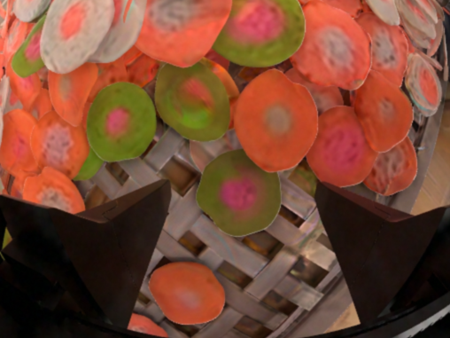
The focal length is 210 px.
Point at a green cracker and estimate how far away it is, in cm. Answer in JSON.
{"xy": [228, 188], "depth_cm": 15.0}
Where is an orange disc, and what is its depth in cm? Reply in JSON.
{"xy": [330, 153], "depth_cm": 14.7}
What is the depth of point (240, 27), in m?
0.116
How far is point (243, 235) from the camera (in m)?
0.151
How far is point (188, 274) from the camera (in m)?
0.144
